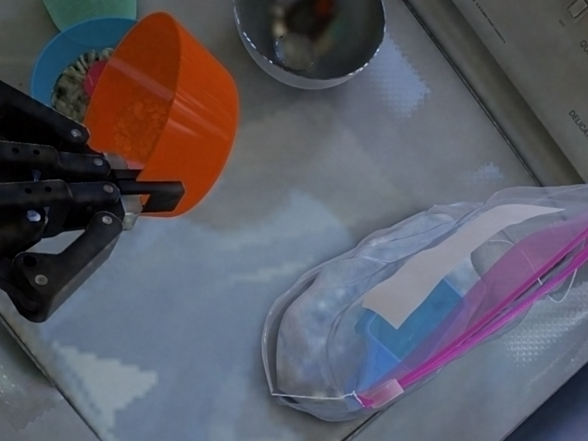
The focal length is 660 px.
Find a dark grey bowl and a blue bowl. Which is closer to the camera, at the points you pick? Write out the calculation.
Dark grey bowl: at (328, 6), depth ≈ 56.0 cm
Blue bowl: at (105, 36), depth ≈ 49.2 cm
Comparison: 49.2 < 56.0
Answer: blue bowl
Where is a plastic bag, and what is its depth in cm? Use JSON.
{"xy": [397, 317], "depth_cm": 36.3}
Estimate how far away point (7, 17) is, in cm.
50.9
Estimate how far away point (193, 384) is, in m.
0.505
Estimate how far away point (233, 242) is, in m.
0.525
